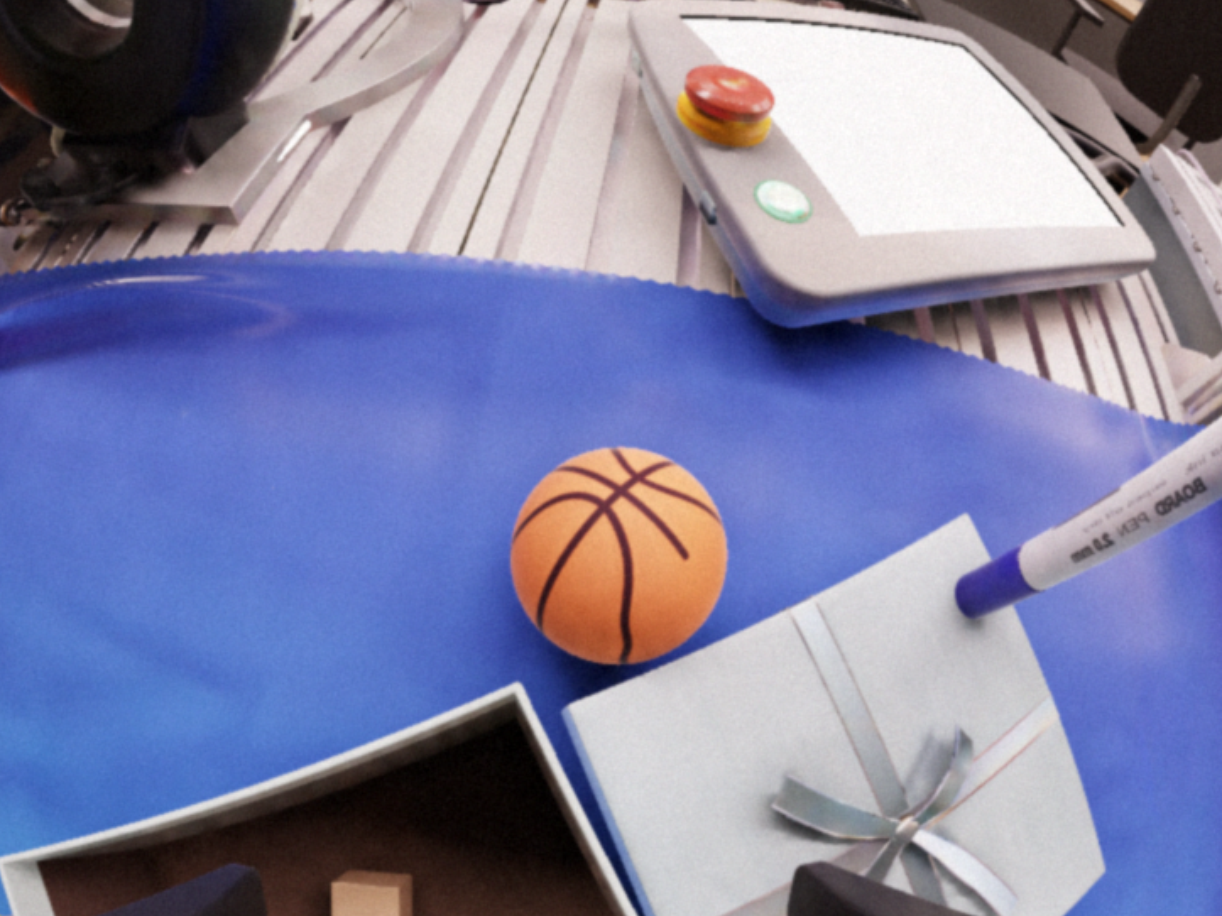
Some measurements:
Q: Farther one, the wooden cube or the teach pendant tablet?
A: the teach pendant tablet
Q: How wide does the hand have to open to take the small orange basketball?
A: 5.6 cm
